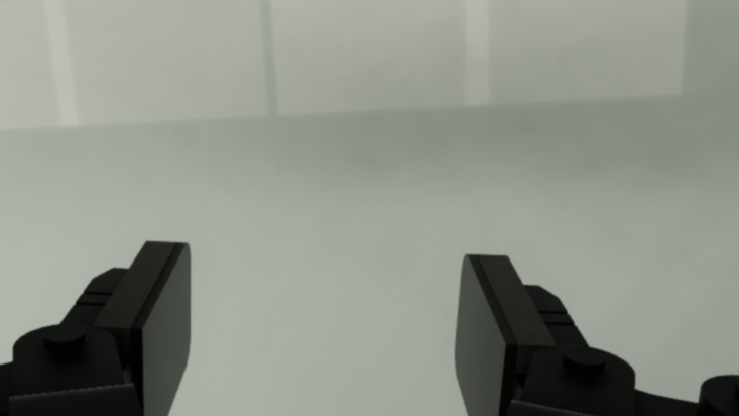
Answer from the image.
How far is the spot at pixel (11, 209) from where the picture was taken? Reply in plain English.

8.7in.

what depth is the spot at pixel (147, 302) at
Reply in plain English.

I'd say 5.0in.

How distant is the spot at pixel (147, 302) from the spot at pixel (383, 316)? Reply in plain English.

Best guess: 4.5in.

